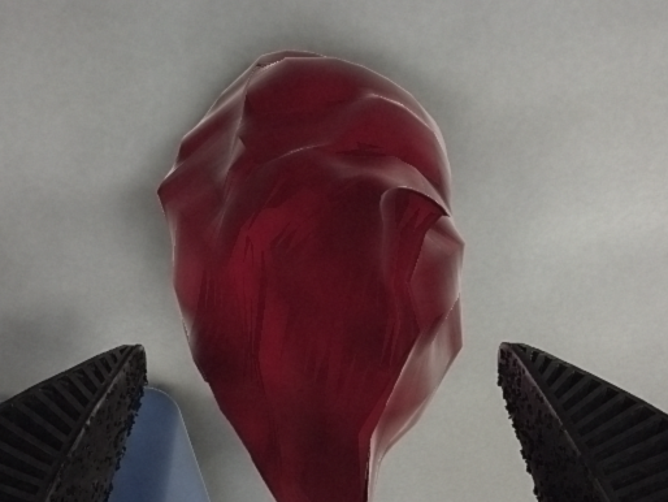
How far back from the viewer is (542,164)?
8.32 inches

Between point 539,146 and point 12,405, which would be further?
point 539,146

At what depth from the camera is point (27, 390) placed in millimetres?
138

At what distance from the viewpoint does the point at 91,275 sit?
0.757 ft

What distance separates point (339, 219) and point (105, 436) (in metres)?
0.065

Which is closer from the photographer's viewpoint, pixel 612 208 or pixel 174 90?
pixel 174 90

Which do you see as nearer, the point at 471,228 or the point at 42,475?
the point at 42,475

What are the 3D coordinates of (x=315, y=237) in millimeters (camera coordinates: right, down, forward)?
(-4, -3, 134)

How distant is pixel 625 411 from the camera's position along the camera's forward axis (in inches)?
5.27

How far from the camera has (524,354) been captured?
0.151 m

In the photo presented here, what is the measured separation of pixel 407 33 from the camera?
0.620ft

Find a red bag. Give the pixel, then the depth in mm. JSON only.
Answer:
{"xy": [282, 198], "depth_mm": 138}

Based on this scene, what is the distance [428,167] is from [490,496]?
0.636 ft

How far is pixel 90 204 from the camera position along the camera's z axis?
0.709 ft

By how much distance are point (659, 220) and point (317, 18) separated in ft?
0.413

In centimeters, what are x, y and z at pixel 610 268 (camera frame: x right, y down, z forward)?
(9.2, 0.6, 23.3)

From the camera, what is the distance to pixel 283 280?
0.143 m

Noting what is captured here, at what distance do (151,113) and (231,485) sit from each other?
6.47 inches
